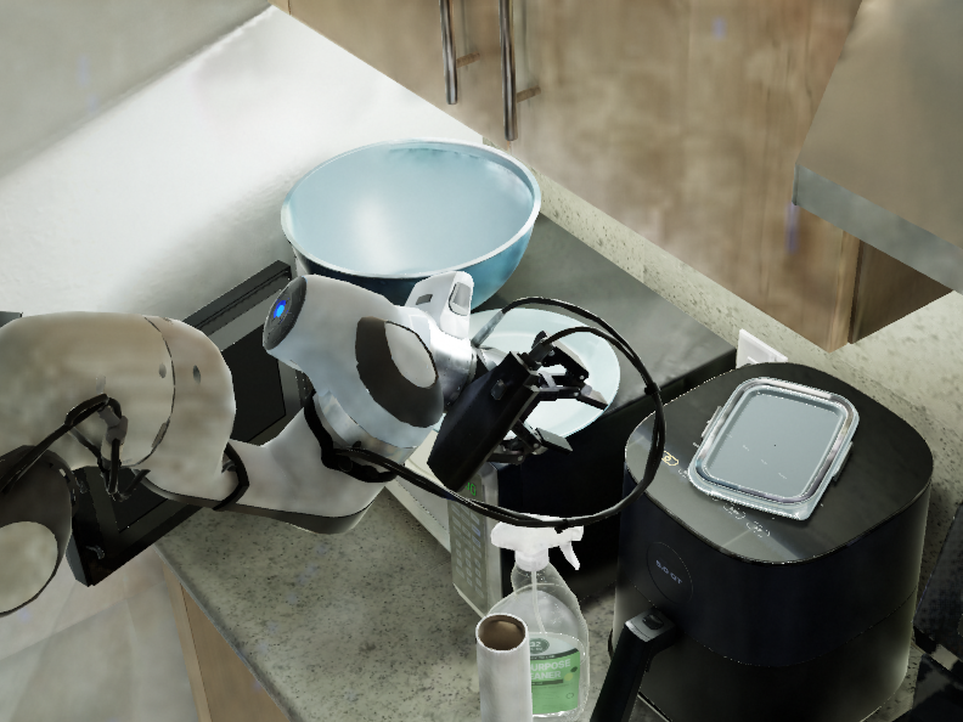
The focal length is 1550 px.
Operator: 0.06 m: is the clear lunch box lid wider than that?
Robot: Yes
